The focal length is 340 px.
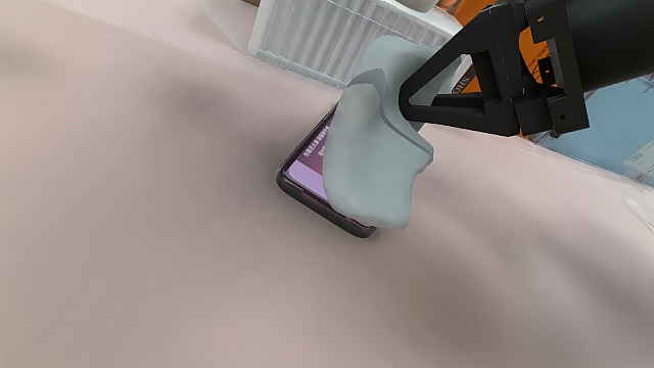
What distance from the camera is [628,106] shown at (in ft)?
1.55

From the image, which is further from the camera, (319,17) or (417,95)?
(319,17)

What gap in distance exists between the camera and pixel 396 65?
20.4 cm

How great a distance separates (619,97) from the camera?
45.8 centimetres

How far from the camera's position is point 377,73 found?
203 mm

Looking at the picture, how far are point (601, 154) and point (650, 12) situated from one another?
0.49 m

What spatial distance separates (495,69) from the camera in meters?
0.18

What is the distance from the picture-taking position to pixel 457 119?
0.21 m

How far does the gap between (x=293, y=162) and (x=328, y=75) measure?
0.489 ft

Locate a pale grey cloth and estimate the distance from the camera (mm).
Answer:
(374, 152), 209 mm

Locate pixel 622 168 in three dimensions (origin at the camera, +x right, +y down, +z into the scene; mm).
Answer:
(485, -26, 562)

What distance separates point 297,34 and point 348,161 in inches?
6.74

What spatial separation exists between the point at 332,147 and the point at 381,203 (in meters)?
0.04

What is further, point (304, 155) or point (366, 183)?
point (304, 155)

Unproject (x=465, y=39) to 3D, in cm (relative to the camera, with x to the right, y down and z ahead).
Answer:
(7.2, -7.5, 17.8)

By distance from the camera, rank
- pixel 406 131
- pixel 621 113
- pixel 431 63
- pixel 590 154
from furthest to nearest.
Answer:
1. pixel 590 154
2. pixel 621 113
3. pixel 406 131
4. pixel 431 63

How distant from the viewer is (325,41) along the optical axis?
320 mm

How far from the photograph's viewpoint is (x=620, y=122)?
1.614ft
